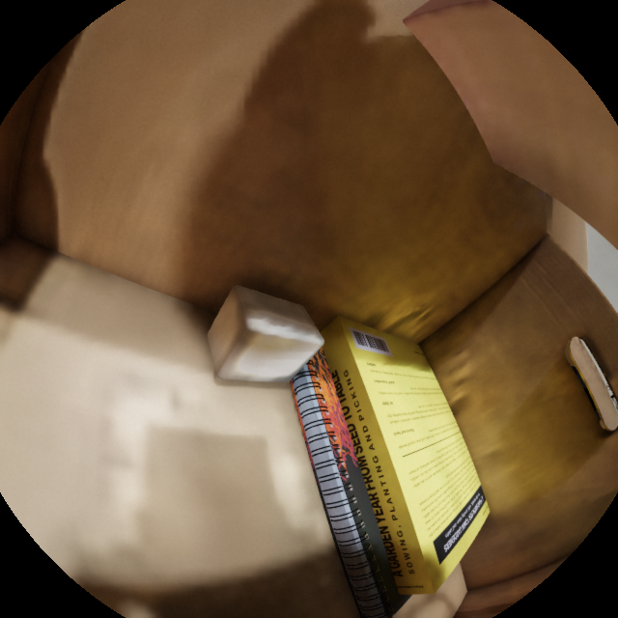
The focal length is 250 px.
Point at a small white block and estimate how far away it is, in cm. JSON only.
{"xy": [281, 331], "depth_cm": 12.0}
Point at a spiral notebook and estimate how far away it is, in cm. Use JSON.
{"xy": [320, 425], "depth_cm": 13.8}
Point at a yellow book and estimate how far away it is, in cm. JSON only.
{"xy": [423, 448], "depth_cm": 14.3}
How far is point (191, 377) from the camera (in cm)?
11.6
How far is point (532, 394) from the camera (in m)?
0.155
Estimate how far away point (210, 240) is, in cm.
12.0
